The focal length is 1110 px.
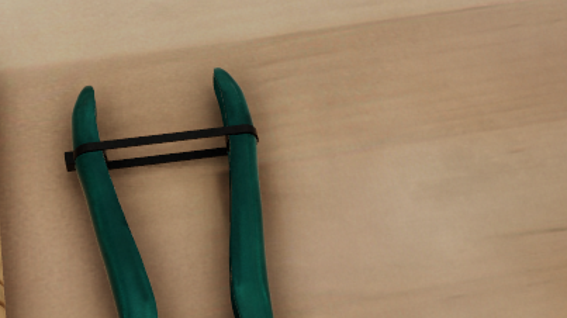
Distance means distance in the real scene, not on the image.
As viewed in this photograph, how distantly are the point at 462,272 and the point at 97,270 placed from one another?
0.345 ft

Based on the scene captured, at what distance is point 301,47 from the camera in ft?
1.18

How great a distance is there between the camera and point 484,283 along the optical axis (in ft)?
1.06

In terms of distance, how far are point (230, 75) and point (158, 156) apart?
3.3cm

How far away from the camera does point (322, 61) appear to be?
357mm

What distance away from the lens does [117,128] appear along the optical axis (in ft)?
1.11

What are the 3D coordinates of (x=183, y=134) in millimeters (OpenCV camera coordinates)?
(-29, -7, 323)

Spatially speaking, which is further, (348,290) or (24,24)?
(24,24)

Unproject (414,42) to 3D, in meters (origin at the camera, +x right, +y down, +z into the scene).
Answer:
(0.042, -0.038, 0.363)

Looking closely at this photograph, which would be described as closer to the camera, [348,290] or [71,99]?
[348,290]

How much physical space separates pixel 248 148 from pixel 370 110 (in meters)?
0.05

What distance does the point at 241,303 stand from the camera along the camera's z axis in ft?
0.99

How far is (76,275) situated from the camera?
0.32 m

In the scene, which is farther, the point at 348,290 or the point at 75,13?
the point at 75,13

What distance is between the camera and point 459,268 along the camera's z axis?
32.5cm

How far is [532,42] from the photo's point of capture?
1.201 feet

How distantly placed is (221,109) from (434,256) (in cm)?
7.8
